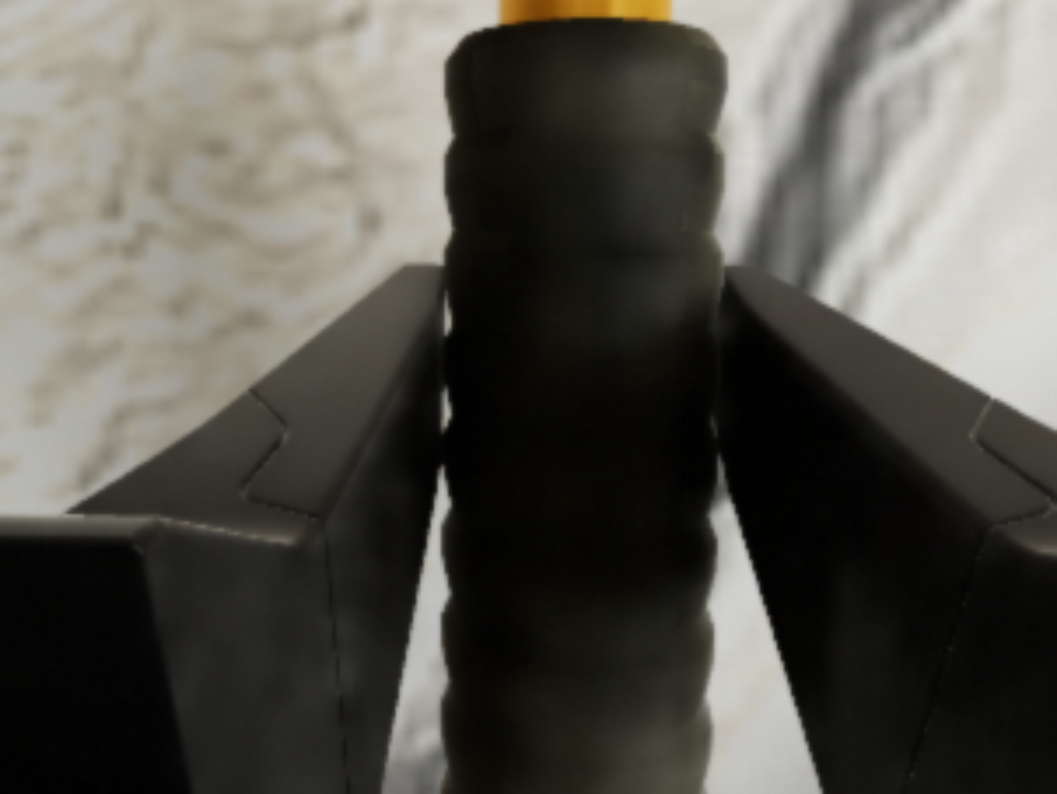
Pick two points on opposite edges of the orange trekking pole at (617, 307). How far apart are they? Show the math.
Physical span ≈ 2.4 cm
Opposite edges: (448, 306), (717, 309)
Span in the image = sqrt((717 - 448)^2 + (309 - 306)^2) = 269 px
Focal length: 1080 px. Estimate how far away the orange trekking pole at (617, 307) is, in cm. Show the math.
Distance from the camera = focal length * physical span / span in the image = 1080 * 2.4 / 269 = 9.6 cm
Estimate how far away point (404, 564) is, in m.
0.087
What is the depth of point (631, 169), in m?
0.091
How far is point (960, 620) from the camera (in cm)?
6.2
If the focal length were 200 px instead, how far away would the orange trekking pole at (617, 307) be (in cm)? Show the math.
Distance from the camera = focal length * physical span / span in the image = 200 * 2.4 / 269 = 1.8 cm
